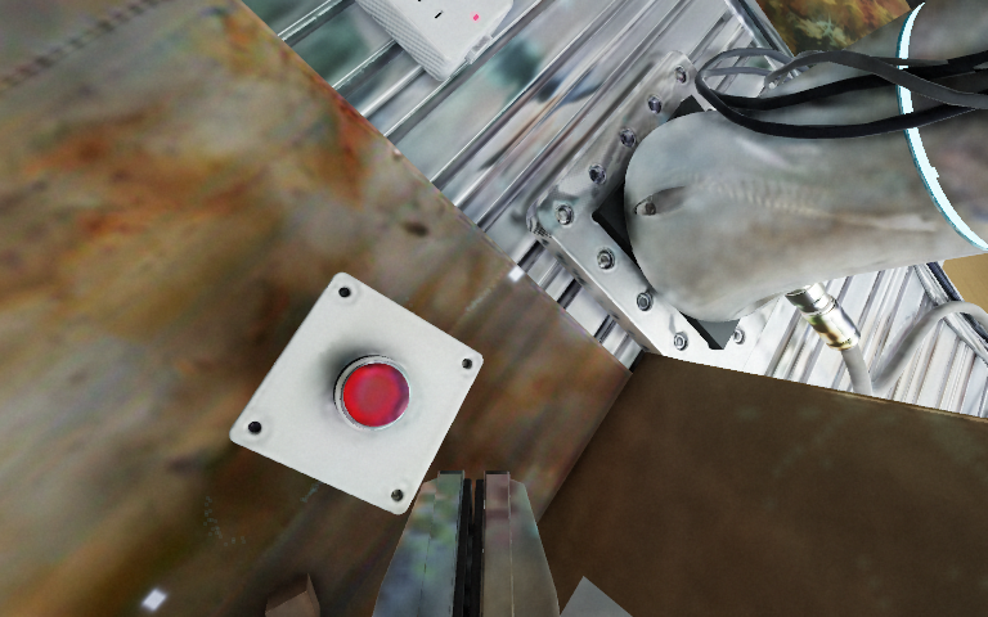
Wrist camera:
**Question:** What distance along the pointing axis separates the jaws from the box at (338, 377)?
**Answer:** Around 7.3 centimetres forward.

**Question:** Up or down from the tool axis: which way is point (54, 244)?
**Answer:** You'd move up.

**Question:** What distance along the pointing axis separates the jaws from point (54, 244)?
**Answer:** Around 13.4 centimetres forward.

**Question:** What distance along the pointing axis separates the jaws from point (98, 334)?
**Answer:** Around 11.9 centimetres forward.

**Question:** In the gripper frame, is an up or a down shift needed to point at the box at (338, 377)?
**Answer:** Go down.

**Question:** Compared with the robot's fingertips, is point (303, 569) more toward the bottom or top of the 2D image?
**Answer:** Point (303, 569) is closer to the bottom edge than the robot's fingertips.

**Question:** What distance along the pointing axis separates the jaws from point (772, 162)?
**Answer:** Around 17.6 centimetres forward.

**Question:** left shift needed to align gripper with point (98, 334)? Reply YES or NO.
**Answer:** YES

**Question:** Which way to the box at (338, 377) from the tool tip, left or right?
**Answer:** My answer: left.

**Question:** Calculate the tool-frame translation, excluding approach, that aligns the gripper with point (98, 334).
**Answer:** Go 18.7 centimetres left and 2.3 centimetres down.

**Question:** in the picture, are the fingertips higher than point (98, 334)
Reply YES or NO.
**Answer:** NO.

